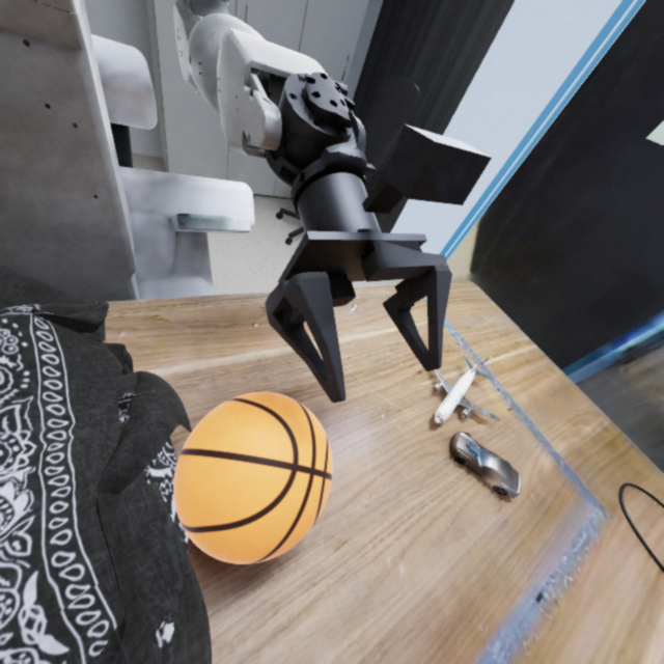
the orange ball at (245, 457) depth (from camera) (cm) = 16.6
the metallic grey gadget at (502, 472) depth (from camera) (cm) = 32.8
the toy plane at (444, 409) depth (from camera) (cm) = 36.2
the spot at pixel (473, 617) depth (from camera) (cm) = 24.7
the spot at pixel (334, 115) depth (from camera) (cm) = 20.2
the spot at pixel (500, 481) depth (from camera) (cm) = 32.7
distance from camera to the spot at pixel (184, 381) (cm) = 29.7
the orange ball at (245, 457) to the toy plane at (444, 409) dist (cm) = 28.2
